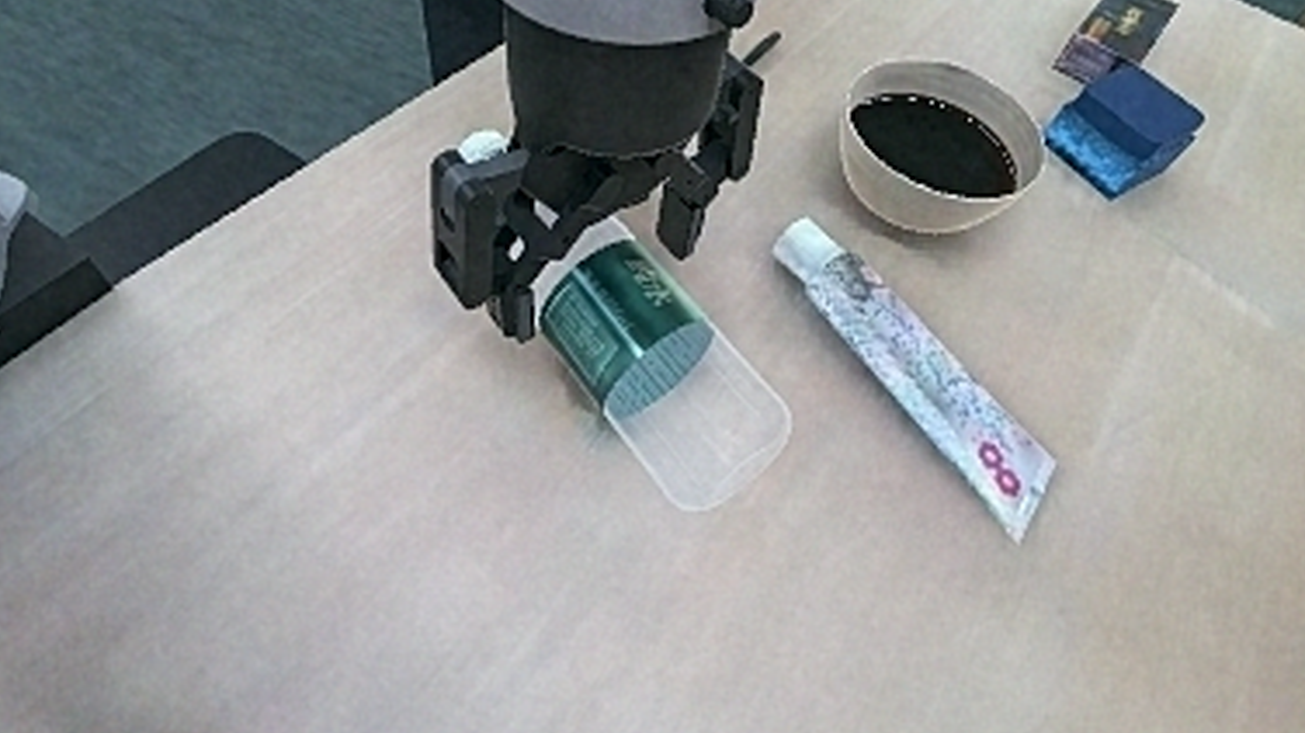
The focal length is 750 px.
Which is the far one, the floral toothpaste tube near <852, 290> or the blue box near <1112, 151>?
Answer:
The blue box
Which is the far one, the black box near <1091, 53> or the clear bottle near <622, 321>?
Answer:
The black box
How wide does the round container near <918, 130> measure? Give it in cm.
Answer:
Approx. 12.0 cm
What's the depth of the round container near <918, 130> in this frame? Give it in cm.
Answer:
Approx. 45.6 cm
